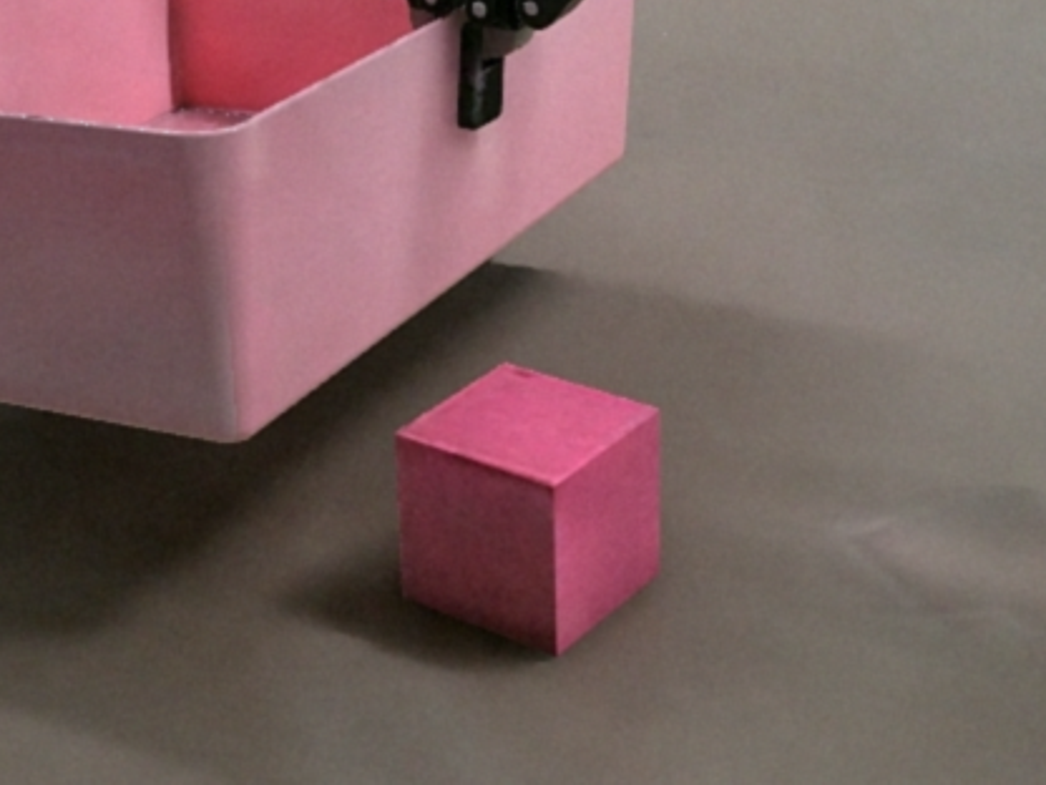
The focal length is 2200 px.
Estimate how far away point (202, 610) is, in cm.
70.8
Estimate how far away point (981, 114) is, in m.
1.09
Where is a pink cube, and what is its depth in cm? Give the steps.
Location: (564, 466)
Opposite edges: (526, 370), (526, 646)
Size in pixels = 646 − 370 = 276 px
Physical size ≈ 9.1 cm
Distance = focal length × physical size / size in pixels = 2200 × 9.1 / 276 = 72.5 cm
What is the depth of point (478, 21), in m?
0.74
